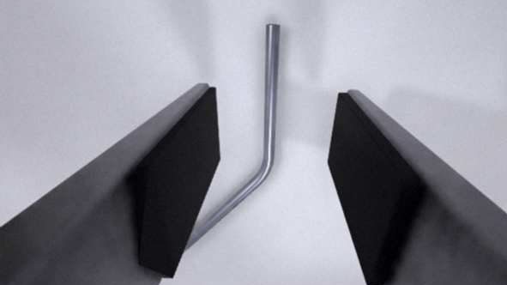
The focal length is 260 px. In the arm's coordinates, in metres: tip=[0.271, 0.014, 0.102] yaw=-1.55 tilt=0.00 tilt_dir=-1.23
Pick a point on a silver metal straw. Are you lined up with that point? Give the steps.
Silver metal straw: pixel (268, 103)
Going straight down, the gripper lands at: (276, 99)
Error right in the picture ≈ -0.004 m
Error up in the picture ≈ -0.001 m
Picture right, in the arm's axes = (cos(yaw), sin(yaw)) = (cos(-1.55), sin(-1.55)) = (0.021, -1.000)
Picture up, in the arm's axes = (-sin(yaw), cos(yaw)) = (1.000, 0.021)
Move = error right × picture right + error up × picture up = -0.004 × (0.021, -1.000) + (-0.001) × (1.000, 0.021) = (-0.001, 0.004) m
Goal = tip + move = (0.271, 0.014) + (-0.001, 0.004) = (0.270, 0.018) m
Distance to move = √((-0.001)² + 0.004²) = 0.004 m
Lined up (within 0.02 m)? 0.004 < 0.02, so yes
